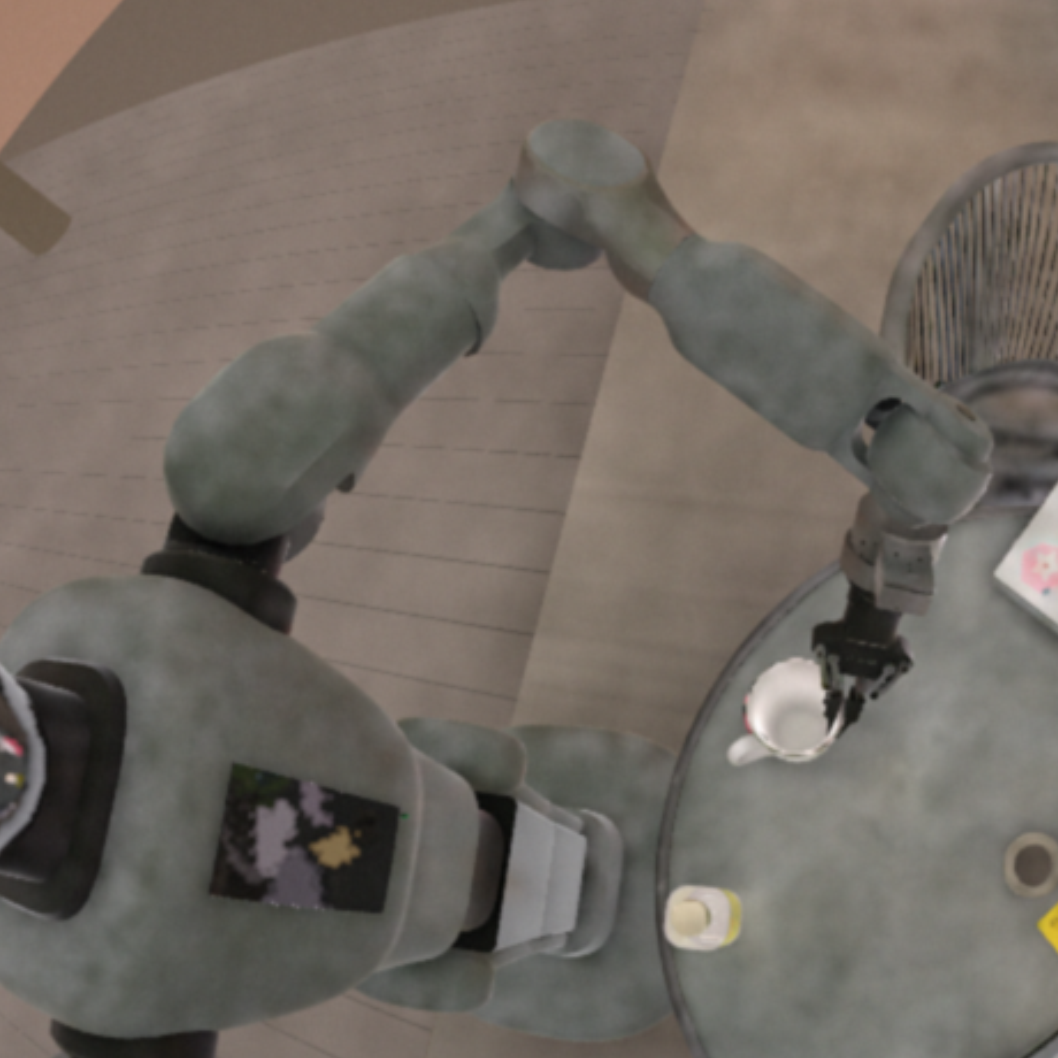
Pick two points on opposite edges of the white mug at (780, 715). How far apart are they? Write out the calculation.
True size: about 9.3 cm
Edges: (745, 703), (837, 735)
Size in the image = sqrt((837 - 745)^2 + (735 - 703)^2) = 97 px
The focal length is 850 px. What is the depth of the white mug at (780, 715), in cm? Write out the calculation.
Distance = focal length * true size / size in the image = 850 * 9.3 / 97 = 81.5 cm
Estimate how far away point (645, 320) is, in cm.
205.4
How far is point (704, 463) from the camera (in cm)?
186.5
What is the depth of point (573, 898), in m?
1.240
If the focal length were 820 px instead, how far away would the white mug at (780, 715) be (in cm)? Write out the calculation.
Distance = focal length * true size / size in the image = 820 * 9.3 / 97 = 78.6 cm
